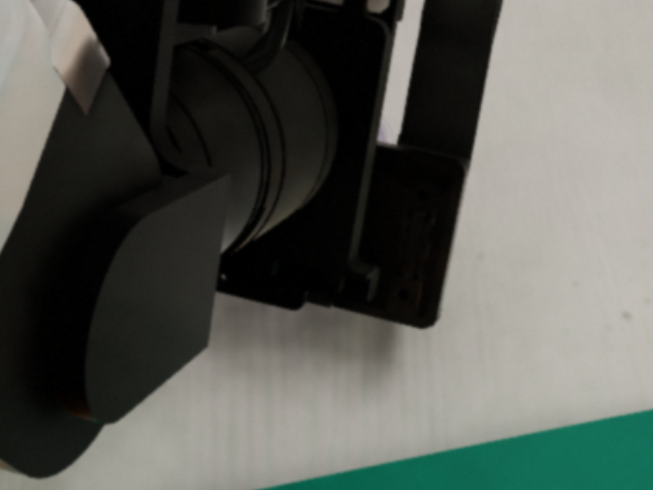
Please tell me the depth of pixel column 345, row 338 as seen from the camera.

43.5 centimetres

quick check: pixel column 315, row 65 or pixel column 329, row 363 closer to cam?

pixel column 315, row 65

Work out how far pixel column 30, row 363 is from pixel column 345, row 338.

24.2 centimetres

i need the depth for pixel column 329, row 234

36.5 centimetres

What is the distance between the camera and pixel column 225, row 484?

39.2 centimetres

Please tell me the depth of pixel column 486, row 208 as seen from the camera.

48.4 centimetres

